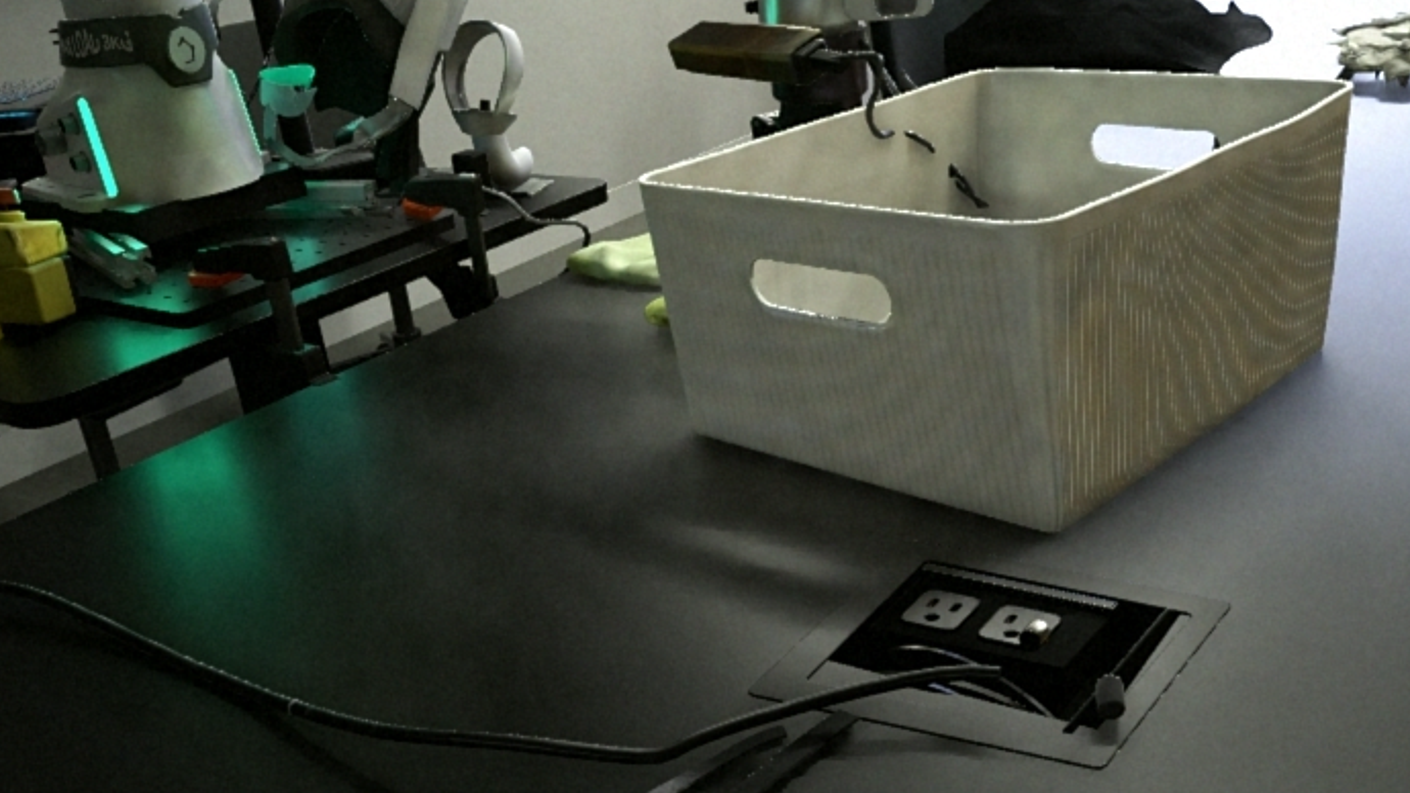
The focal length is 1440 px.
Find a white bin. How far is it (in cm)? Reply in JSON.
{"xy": [1157, 274], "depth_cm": 77.6}
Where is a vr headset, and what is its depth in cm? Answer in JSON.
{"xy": [403, 3], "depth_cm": 122.5}
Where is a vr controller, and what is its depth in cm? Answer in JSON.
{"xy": [487, 127], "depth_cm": 135.3}
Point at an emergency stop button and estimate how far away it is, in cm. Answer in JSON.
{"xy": [3, 256], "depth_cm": 105.5}
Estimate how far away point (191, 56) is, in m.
1.15
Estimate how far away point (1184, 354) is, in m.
0.82
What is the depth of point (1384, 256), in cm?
115.3
